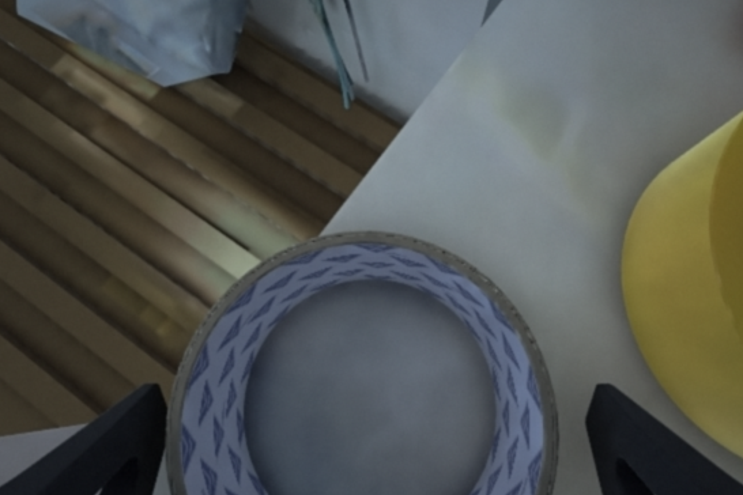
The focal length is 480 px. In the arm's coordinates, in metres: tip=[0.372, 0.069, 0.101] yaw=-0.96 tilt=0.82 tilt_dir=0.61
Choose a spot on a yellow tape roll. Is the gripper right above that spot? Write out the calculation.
Yellow tape roll: at (720, 244)
Going straight down, the gripper lands at: (380, 393)
Error right in the image ≈ 0.080 m
Error up in the image ≈ 0.034 m
Image right, in the arm's axes = (cos(yaw), sin(yaw)) = (cos(-0.96), sin(-0.96)) = (0.574, -0.819)
Image up, in the arm's axes = (-sin(yaw), cos(yaw)) = (0.819, 0.574)
Move = error right × image right + error up × image up = 0.080 × (0.574, -0.819) + 0.034 × (0.819, 0.574) = (0.074, -0.046) m
New position = tip + move = (0.372, 0.069) + (0.074, -0.046) = (0.446, 0.023) m
Length of the move = √(0.074² + (-0.046)²) = 0.087 m
Lined up (within 0.02 m)? 0.087 ≥ 0.02, so no
